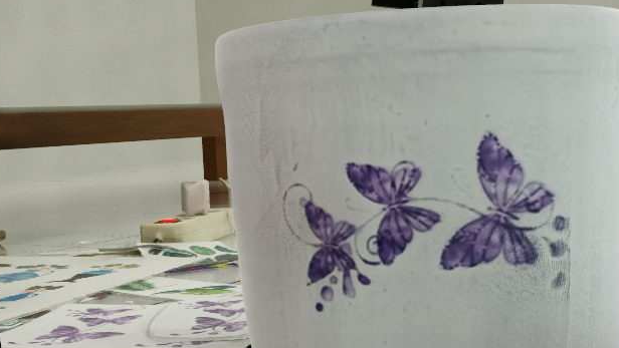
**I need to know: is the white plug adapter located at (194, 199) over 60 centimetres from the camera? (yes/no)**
Yes

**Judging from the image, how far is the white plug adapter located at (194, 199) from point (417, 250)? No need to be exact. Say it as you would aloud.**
Ninety-one centimetres

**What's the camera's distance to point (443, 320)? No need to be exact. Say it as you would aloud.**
Forty-seven centimetres

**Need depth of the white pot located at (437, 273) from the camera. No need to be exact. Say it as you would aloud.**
Forty-six centimetres

